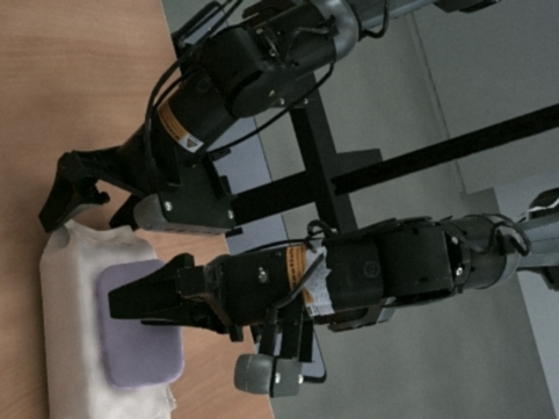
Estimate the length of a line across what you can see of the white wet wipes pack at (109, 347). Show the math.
Physical size ≈ 12.7 cm
Opposite edges: (46, 352), (182, 342)
Size in the image = √((182 - 46)² + (352 - 342)²) = 136 px
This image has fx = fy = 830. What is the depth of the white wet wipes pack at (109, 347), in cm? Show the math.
Distance = focal length × physical size / size in the image = 830 × 12.7 / 136 = 77.5 cm
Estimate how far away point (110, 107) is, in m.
0.911
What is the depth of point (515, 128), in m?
1.135
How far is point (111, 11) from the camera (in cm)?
95.0
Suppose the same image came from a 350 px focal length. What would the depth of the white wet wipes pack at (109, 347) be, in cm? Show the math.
Distance = focal length × physical size / size in the image = 350 × 12.7 / 136 = 32.7 cm
